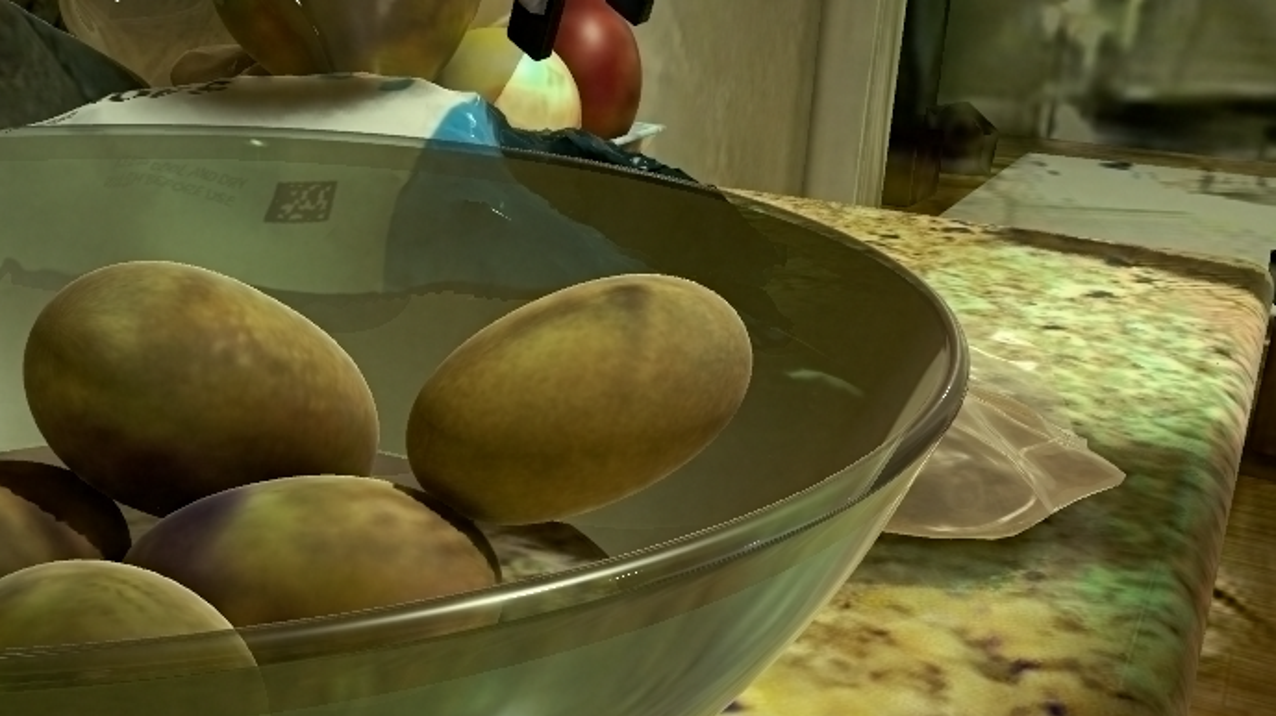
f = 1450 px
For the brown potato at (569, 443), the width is 4.4cm.
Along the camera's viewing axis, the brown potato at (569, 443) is 28.0cm out.
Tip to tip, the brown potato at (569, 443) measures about 7.3cm.
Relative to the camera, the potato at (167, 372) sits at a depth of 28.1cm.
